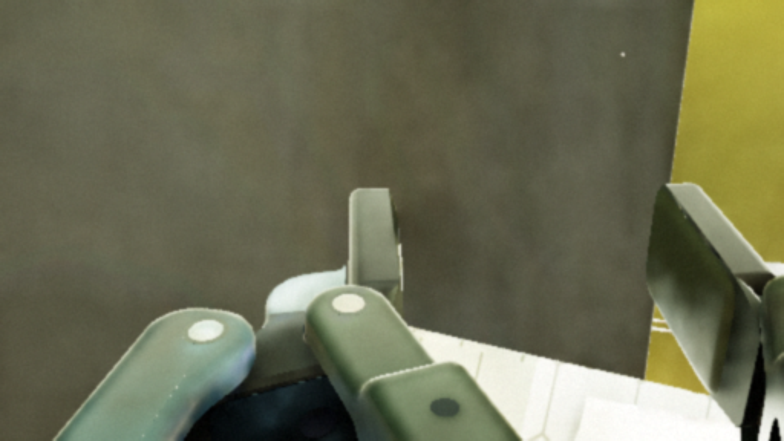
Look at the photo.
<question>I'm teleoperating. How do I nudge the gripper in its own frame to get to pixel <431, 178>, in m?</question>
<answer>Left: 0.001 m, then down: 0.064 m, then forward: 0.171 m</answer>
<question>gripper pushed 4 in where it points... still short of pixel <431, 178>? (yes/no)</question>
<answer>Yes</answer>
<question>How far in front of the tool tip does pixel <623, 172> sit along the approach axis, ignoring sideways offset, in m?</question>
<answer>About 0.218 m</answer>
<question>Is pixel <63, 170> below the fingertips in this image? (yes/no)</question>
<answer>No</answer>
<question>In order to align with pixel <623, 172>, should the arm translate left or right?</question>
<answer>Right</answer>
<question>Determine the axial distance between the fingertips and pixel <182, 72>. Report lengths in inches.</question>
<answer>About 5.6 in</answer>
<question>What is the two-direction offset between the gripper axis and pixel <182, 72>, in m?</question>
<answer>Left: 0.086 m, then down: 0.012 m</answer>
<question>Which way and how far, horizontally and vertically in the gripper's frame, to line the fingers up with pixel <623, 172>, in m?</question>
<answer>Right: 0.089 m, then down: 0.083 m</answer>
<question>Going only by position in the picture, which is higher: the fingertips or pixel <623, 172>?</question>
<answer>Pixel <623, 172></answer>
